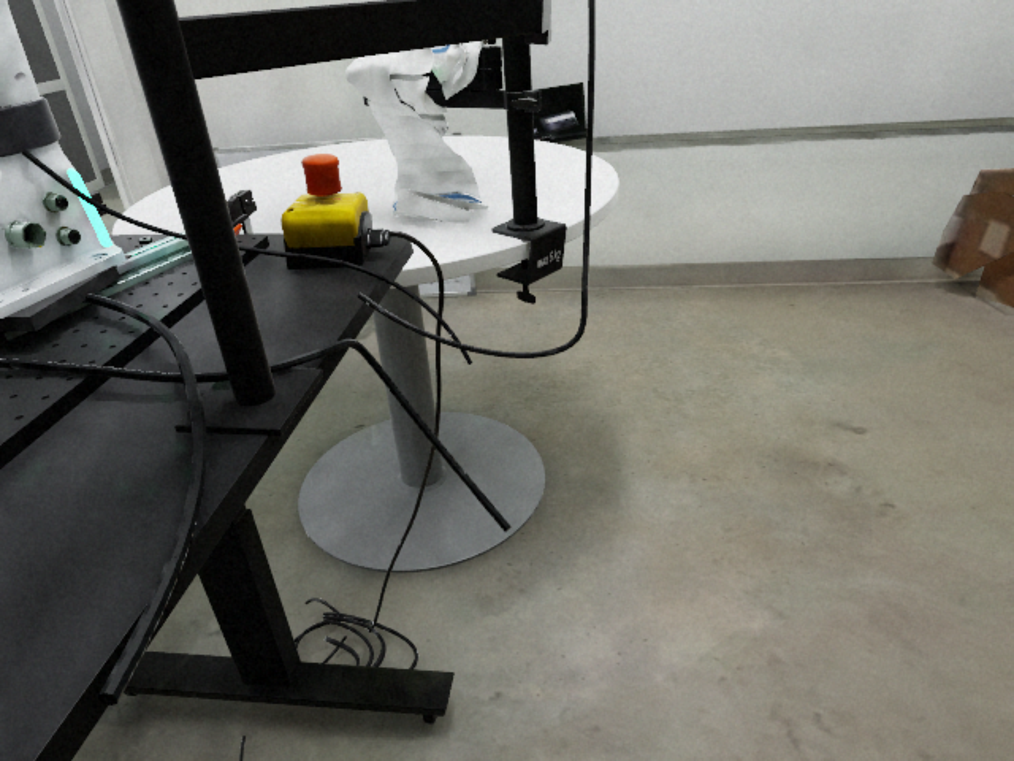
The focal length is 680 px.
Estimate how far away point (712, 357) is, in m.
2.085
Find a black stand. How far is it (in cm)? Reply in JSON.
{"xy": [545, 248], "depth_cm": 98.9}
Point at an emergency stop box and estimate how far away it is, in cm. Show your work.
Location: (324, 211)
Opposite edges: (284, 247), (359, 191)
Apparent span = √((359 - 284)² + (247 - 191)²) = 94 px
Real span ≈ 9.9 cm
Depth = focal length · real span / apparent span = 680 · 9.9 / 94 = 71.6 cm
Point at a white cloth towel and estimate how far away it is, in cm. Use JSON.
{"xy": [438, 178], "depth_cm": 109.6}
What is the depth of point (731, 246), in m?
2.459
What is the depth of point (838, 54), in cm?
211.1
